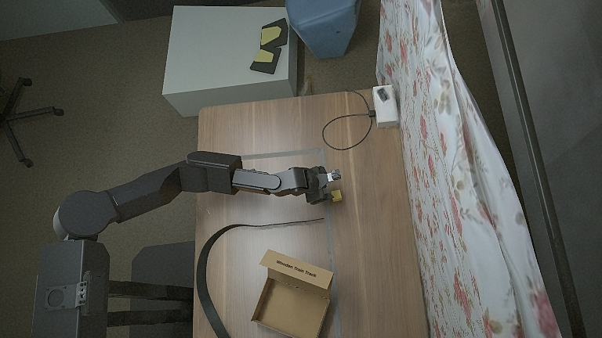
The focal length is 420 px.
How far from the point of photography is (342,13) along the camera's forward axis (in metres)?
2.19

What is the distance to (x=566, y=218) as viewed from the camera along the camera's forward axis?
69.37 inches

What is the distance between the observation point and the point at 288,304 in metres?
1.34

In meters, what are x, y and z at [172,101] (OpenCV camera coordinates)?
(-0.729, -0.383, 2.400)

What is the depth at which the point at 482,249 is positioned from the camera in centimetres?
67.7

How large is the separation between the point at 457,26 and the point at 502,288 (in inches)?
88.92

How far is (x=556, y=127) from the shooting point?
176.7 centimetres

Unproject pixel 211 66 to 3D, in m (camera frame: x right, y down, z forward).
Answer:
(-0.494, -0.567, 2.334)

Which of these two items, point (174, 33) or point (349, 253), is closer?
point (349, 253)

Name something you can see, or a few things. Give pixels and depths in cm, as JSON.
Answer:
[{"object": "brown cardboard box", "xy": [291, 314], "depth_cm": 132.6}, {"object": "belt", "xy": [210, 314], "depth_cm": 135.4}, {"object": "white power box", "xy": [386, 118], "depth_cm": 143.8}]

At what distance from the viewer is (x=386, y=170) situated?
4.694ft

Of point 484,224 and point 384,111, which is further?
point 384,111

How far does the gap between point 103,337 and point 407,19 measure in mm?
1047

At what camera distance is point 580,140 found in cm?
159.5

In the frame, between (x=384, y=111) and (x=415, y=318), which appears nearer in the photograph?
(x=415, y=318)

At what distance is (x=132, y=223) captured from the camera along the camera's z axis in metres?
2.43

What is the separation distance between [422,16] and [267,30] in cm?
164.2

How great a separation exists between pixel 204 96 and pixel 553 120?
1.72 m
